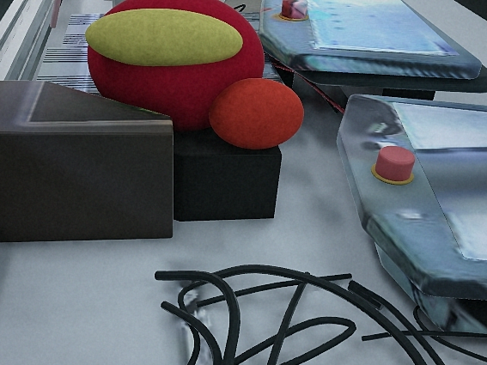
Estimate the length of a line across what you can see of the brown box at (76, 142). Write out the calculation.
Real size ≈ 12.3 cm
Edges: (76, 89), (76, 240)
Size in pixels = 240 - 89 = 151 px
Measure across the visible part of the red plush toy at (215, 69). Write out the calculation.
Real size ≈ 15.9 cm
Edges: (86, 38), (289, 88)
Size in pixels = sqrt((289 - 86)^2 + (88 - 38)^2) = 209 px
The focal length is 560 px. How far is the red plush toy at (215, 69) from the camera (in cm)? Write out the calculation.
Depth = focal length * real size / size in pixels = 560 * 15.9 / 209 = 42.6 cm
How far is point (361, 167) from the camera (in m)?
0.47
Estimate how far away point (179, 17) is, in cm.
41.4
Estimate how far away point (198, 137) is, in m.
0.48
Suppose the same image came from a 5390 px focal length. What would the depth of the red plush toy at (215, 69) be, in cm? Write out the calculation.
Depth = focal length * real size / size in pixels = 5390 * 15.9 / 209 = 410.1 cm
